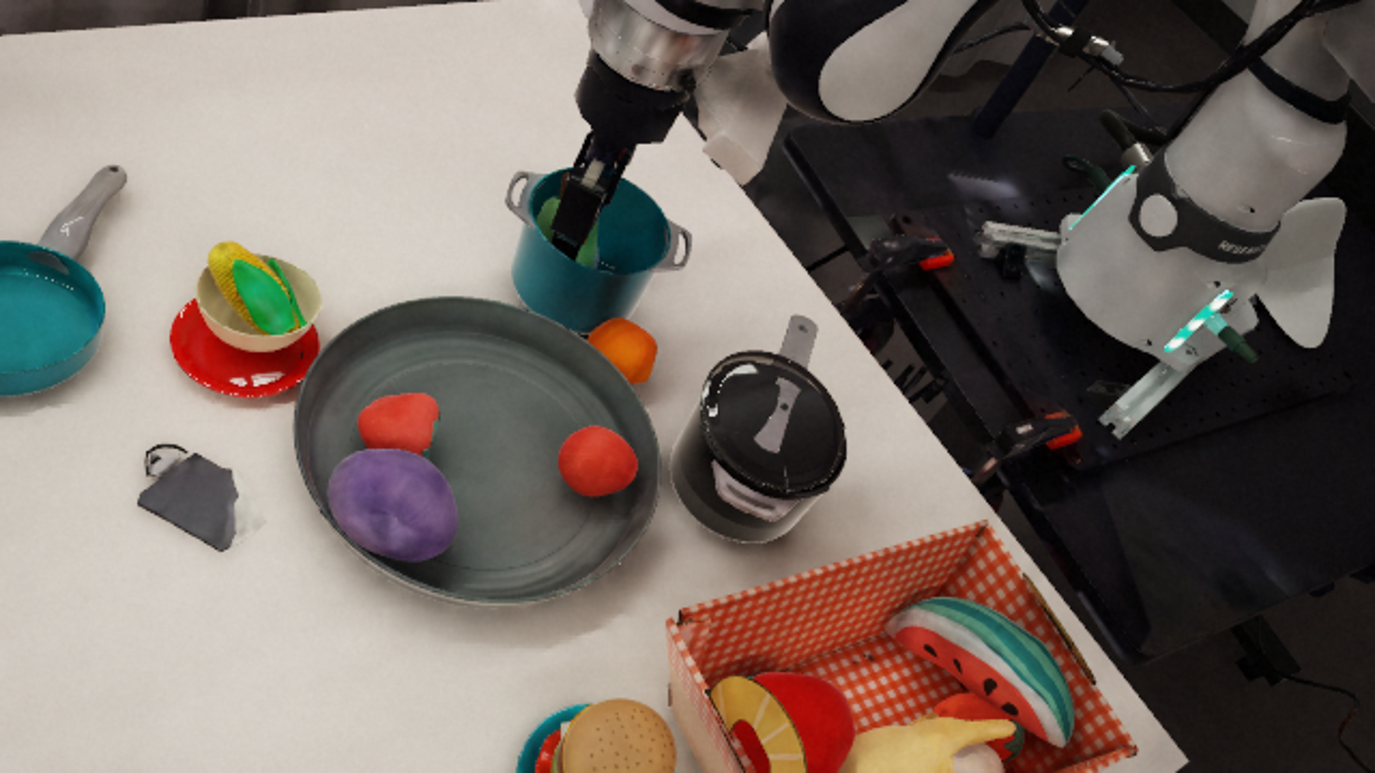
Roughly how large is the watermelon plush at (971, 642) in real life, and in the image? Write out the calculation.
Physical size: about 12.4 cm
Edge pixels: (913, 603), (1073, 711)
Size in the image = sqrt((1073 - 913)^2 + (711 - 603)^2) = 193 px
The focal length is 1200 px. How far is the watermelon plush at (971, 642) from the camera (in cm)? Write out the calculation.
Distance from the camera = focal length * physical size / size in the image = 1200 * 12.4 / 193 = 77.1 cm
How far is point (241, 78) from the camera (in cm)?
99.0
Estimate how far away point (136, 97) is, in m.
0.94
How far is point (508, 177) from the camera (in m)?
1.03
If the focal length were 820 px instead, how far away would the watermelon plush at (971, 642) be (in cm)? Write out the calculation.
Distance from the camera = focal length * physical size / size in the image = 820 * 12.4 / 193 = 52.7 cm
